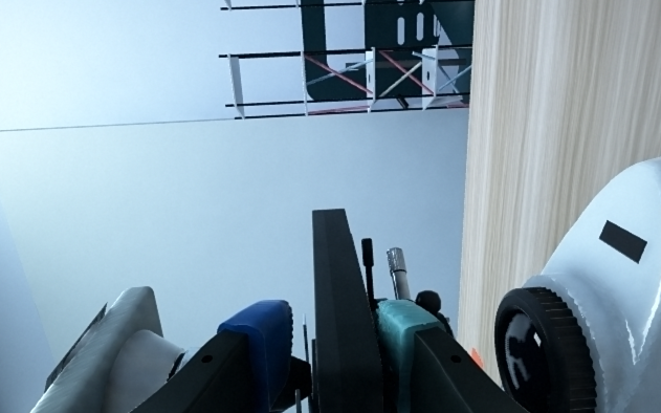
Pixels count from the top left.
Is pixel x=609, y=82 at less than 0.1 meters from the camera?
[1] Yes [2] No
2
At what distance from the camera does pixel x=224, y=235 appear?
[1] 0.44 meters [2] 1.63 meters [3] 1.05 meters [4] 0.68 meters
2
Depth reading at pixel x=333, y=129?
[1] 3.04 meters [2] 1.52 meters
2
